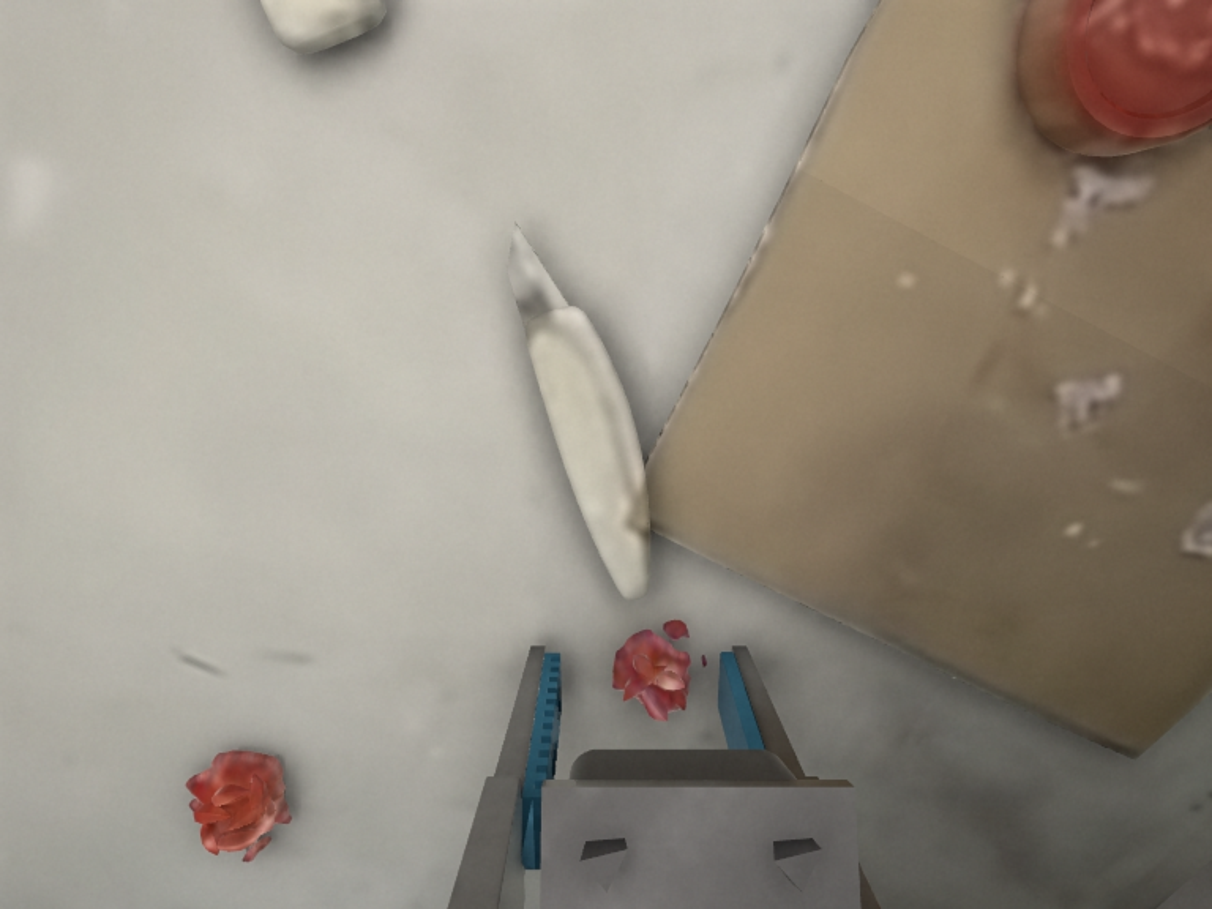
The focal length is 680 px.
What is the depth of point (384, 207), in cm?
14.1
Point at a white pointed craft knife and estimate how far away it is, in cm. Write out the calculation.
Location: (624, 535)
Edges: (535, 252), (648, 590)
Size in the image = √((648 - 535)² + (590 - 252)²) = 356 px
Real size ≈ 7.6 cm
Distance = focal length × real size / size in the image = 680 × 7.6 / 356 = 14.5 cm
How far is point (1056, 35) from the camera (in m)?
0.12
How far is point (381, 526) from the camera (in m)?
0.16
